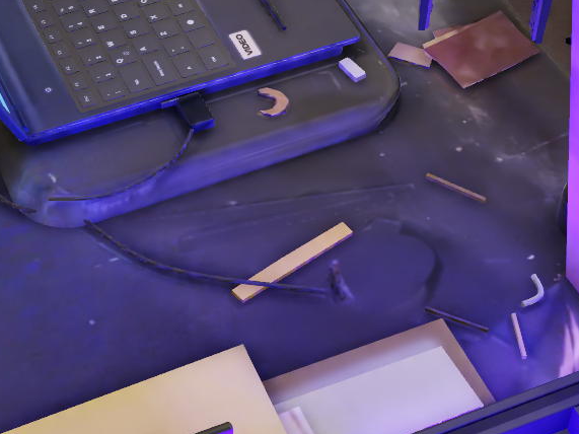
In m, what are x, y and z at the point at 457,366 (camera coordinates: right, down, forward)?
(0.098, 0.087, 0.924)

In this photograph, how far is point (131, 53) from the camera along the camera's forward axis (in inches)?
41.30

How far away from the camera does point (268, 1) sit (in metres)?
1.078

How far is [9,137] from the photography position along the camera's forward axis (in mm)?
1017

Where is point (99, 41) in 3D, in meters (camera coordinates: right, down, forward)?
(-0.127, -0.118, 1.057)

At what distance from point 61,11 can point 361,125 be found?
0.724 feet

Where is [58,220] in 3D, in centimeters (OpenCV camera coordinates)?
(-14.4, 0.2, 98.7)

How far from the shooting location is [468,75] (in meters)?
1.085

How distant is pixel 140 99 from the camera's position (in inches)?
40.17

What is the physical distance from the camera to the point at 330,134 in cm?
103.8

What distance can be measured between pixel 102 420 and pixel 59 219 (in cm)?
16.2

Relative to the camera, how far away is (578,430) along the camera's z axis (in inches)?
34.38

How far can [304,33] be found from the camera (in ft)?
3.496

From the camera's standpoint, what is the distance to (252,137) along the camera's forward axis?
1.023m
